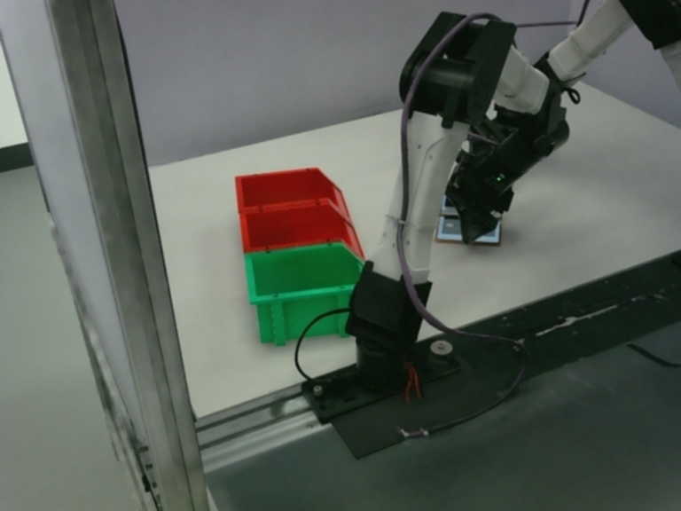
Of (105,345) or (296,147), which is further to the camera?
(296,147)

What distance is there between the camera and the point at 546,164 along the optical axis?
5.027 feet

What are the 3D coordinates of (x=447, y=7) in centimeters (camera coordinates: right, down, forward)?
(22.9, -53.2, 176.8)

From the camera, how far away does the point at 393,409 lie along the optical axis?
3.277ft

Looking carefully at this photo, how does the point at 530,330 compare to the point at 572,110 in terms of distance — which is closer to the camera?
the point at 530,330

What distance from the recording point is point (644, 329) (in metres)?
1.110

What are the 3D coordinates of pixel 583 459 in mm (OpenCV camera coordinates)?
(272, 228, 922)

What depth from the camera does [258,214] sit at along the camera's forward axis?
1.267 metres

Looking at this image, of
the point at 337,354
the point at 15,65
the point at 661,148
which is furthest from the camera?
the point at 661,148

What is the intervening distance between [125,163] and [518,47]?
1.608 meters

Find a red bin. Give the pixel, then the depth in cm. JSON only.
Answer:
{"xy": [319, 229], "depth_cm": 129.9}

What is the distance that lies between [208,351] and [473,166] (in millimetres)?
482

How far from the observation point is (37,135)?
1.267 m

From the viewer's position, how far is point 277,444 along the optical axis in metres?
0.961

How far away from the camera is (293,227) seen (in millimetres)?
1290

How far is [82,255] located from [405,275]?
44.3cm

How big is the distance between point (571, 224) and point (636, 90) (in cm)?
58.4

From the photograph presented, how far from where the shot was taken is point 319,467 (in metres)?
0.929
